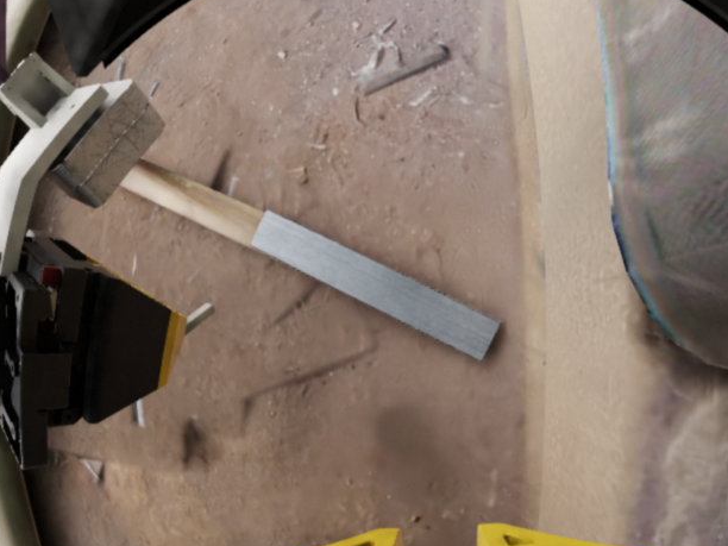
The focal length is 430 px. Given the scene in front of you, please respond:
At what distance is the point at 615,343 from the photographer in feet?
0.436

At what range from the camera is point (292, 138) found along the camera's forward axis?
10.36 inches

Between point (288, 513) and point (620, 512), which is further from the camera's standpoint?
point (288, 513)

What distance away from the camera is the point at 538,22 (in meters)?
0.208

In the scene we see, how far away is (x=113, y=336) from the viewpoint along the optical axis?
0.144 meters

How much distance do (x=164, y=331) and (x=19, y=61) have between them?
1.116ft

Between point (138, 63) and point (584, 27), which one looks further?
point (138, 63)

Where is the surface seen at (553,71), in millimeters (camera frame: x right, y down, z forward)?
(95, -107, 192)

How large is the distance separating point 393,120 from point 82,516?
1.308 ft

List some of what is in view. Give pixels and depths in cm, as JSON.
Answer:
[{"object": "long thin brown bar", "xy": [244, 219], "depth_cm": 26.0}, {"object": "grey metal strip", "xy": [364, 287], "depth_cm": 24.1}]

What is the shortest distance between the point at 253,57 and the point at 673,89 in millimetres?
278

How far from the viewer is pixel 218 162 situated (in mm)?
271

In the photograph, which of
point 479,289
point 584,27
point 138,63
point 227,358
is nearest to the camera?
point 584,27

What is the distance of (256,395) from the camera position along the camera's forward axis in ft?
0.834

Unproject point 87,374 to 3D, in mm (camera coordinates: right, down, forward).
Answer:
(-109, 36, 141)

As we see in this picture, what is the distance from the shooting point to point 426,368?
239mm

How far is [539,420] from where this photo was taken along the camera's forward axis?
0.739ft

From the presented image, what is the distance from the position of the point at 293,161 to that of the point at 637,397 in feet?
0.743
